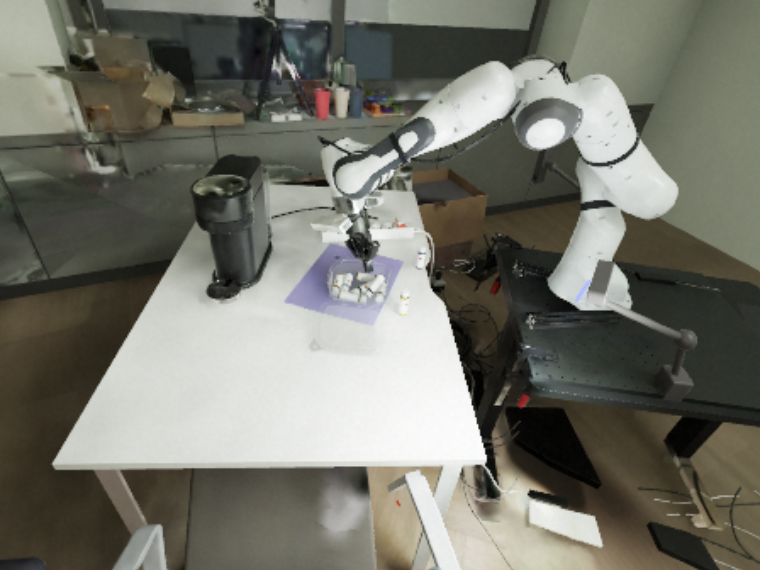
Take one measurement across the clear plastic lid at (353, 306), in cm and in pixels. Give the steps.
True span ≈ 15.8 cm
Endpoints: (324, 302), (383, 311)
Apparent span = √((383 − 324)² + (311 − 302)²) = 60 px
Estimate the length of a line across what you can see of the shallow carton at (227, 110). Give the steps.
True span ≈ 40.9 cm
Endpoints: (171, 116), (259, 107)
Apparent span = √((259 − 171)² + (116 − 107)²) = 88 px
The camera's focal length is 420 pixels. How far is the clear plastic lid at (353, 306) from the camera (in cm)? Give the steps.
Distance from the camera = focal length × true span / apparent span = 420 × 15.8 / 60 = 110.6 cm
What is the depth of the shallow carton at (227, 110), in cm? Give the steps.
Distance from the camera = focal length × true span / apparent span = 420 × 40.9 / 88 = 195.2 cm
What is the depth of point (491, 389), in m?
1.52
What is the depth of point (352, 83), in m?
2.36
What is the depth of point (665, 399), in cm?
99.8
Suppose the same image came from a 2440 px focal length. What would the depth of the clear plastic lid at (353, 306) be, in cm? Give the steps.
Distance from the camera = focal length × true span / apparent span = 2440 × 15.8 / 60 = 642.5 cm
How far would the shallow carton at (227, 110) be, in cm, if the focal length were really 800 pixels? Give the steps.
Distance from the camera = focal length × true span / apparent span = 800 × 40.9 / 88 = 371.8 cm
